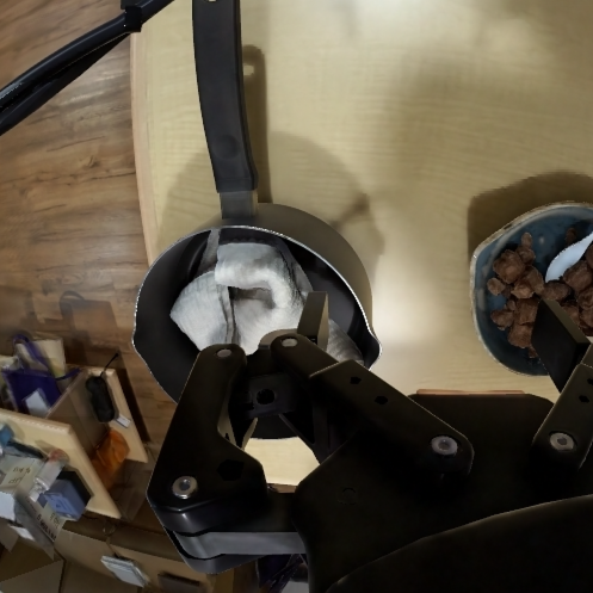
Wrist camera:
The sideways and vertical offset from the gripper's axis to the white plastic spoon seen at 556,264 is 0.153 m right and 0.041 m down.
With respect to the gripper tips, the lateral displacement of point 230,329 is 0.144 m left.
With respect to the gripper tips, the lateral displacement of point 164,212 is 0.223 m left.
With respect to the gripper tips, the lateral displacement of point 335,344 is 0.052 m left.
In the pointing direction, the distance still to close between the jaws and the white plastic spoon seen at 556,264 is 0.181 m.
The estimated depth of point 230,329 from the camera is 0.331 m.
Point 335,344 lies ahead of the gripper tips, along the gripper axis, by 0.125 m.
